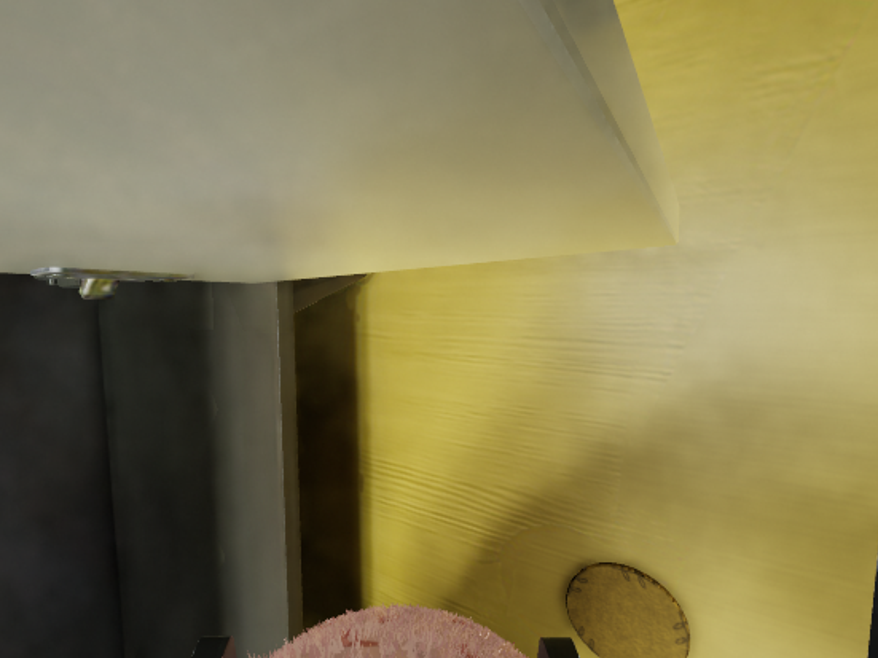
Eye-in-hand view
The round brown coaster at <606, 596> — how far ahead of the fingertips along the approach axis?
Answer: Approximately 6.3 inches.
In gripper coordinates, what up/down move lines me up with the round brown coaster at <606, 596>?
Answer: It's 6.6 inches down.
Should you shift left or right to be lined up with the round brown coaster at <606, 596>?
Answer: Right, no doubt.
